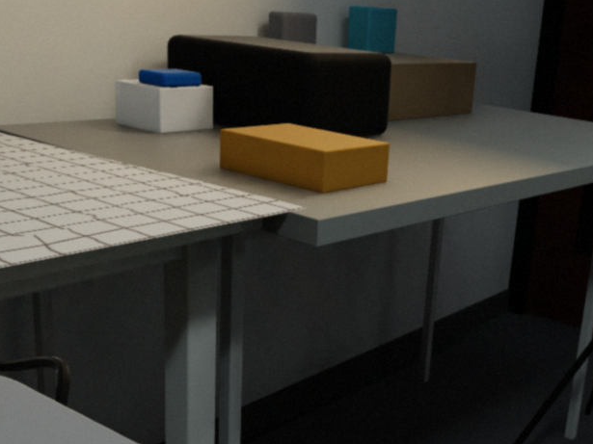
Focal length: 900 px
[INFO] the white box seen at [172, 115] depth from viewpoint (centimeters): 146.7
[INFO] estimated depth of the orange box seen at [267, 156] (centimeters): 115.1
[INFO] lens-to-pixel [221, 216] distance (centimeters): 96.8
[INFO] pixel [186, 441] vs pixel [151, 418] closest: pixel [186, 441]
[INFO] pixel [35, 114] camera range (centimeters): 150.7
